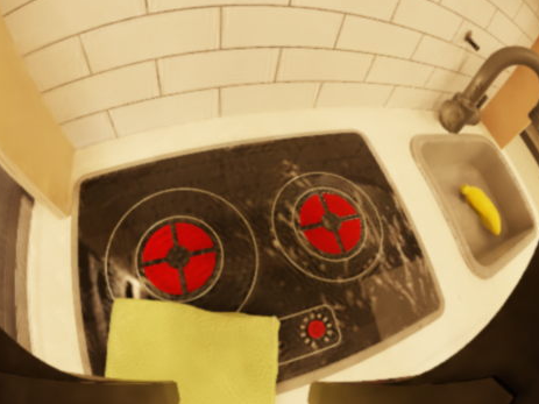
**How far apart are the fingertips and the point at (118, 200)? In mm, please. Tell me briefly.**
About 161 mm.

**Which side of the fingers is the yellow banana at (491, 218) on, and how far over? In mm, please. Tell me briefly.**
Should be 371 mm to the right.

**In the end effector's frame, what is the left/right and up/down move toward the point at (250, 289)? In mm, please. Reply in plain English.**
4 mm to the right and 14 mm up in the tool frame.

